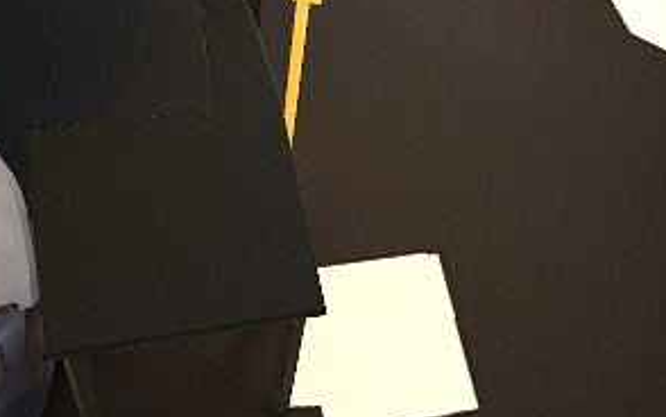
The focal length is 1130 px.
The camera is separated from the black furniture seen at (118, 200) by 6.2 feet.
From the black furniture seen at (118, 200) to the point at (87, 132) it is 0.5 feet.
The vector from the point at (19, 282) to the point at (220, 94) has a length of 1.7 feet.
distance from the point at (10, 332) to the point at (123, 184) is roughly 1.2 feet
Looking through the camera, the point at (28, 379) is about 6.6 feet away.
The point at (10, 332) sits 6.6 feet from the camera.
